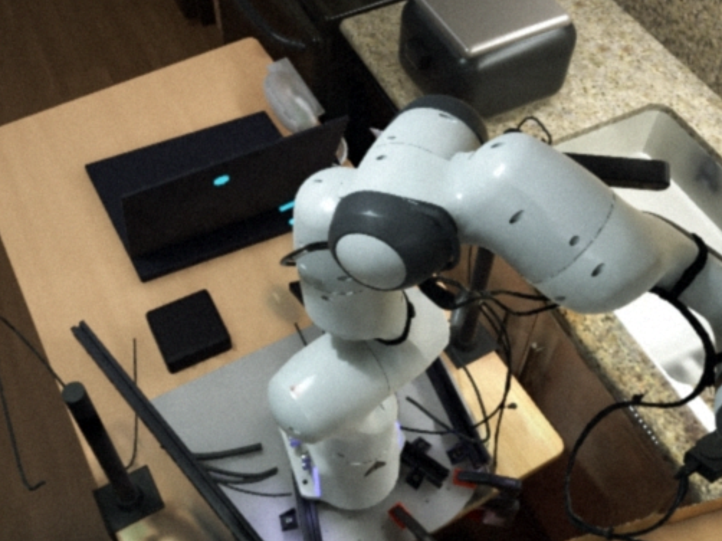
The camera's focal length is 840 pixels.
**depth from camera for the kitchen appliance at (505, 17)
Round it.**
1.6 metres.

**Quick one: depth of the laptop at (249, 190)? Round it.**
1.5 metres.

**Is the point at (567, 304) or is the point at (94, 425) the farther one from the camera?**
The point at (94, 425).

**Which is at a greater distance from the camera, the point at (531, 92) or the point at (160, 445)?**
The point at (531, 92).

**What depth would a depth sensor at the camera report for the point at (370, 425)? Round it.**
1.1 metres.

